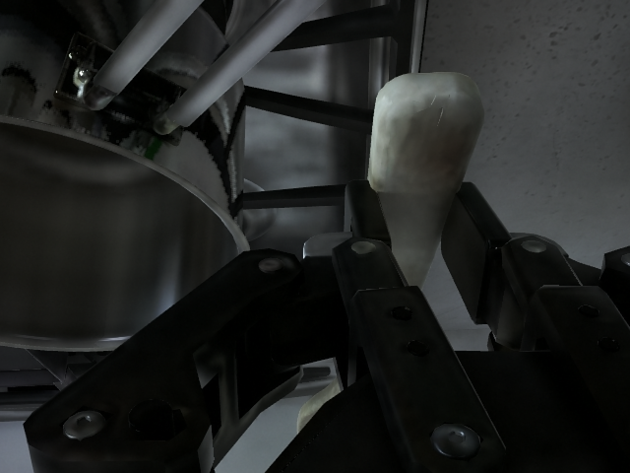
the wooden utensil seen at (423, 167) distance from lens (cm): 15
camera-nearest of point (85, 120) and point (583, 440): point (583, 440)
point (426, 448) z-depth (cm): 7
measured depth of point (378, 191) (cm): 16
